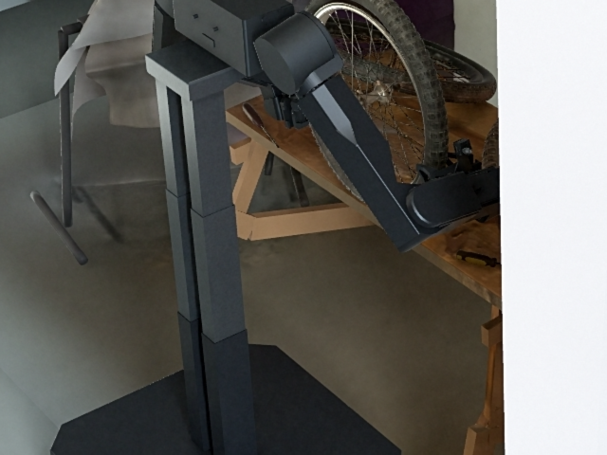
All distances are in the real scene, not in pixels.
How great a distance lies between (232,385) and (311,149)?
61.1 centimetres

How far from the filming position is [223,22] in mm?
3305

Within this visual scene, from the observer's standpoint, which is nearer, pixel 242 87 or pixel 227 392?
pixel 227 392

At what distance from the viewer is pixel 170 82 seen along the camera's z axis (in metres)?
3.357

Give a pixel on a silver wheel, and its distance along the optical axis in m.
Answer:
(385,96), 3.612 m

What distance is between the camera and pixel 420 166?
139.87 inches

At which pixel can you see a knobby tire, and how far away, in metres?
(433, 101), 3.484 metres

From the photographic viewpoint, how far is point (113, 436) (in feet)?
12.965

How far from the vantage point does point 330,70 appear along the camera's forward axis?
10.567 feet

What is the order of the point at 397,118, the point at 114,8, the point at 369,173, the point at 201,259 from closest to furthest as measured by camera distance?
the point at 369,173 → the point at 201,259 → the point at 397,118 → the point at 114,8

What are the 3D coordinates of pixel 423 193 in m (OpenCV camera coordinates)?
(0.216, -0.061, 3.208)

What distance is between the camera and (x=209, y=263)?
353.3 cm

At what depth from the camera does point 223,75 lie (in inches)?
131.29

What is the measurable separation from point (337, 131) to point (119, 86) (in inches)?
68.04

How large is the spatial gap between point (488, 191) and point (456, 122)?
0.745m

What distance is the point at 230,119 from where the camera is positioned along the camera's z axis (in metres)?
4.182

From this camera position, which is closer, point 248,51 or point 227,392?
point 248,51

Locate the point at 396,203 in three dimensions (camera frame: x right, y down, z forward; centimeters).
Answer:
(16.7, -4.3, 319.1)

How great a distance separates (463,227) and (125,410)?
89.6 centimetres

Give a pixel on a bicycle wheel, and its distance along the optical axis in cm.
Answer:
(486,80), 415.1 cm
